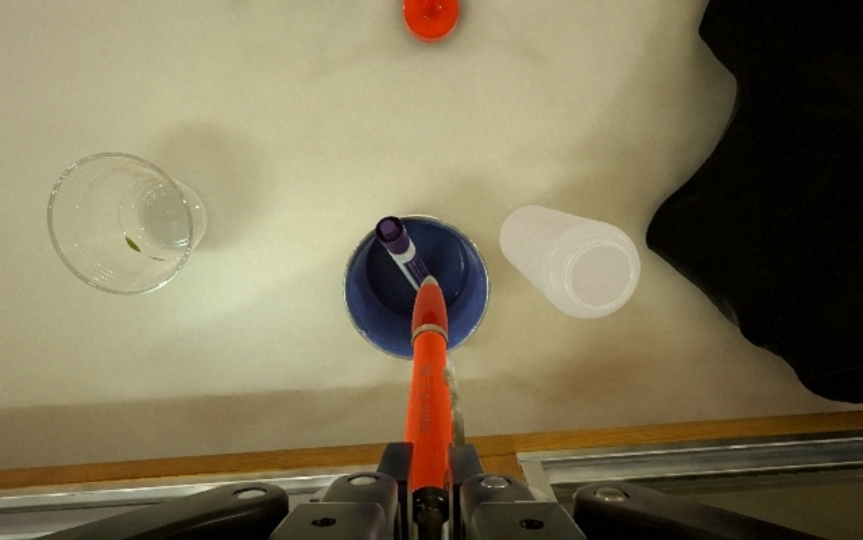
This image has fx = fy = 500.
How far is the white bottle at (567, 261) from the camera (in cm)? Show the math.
Real span ≈ 5.3 cm
Endpoints: (556, 307), (579, 216)
Span in pixels = √((579 - 556)² + (307 - 216)²) = 94 px
Distance = focal length · real span / span in pixels = 500 · 5.3 / 94 = 28.2 cm
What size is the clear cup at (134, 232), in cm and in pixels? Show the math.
Real span ≈ 9.6 cm
Endpoints: (56, 181), (183, 265)
Span in pixels = √((183 - 56)² + (265 - 181)²) = 152 px
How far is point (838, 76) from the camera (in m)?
0.339
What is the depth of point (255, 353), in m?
0.431
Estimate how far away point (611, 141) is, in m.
0.405
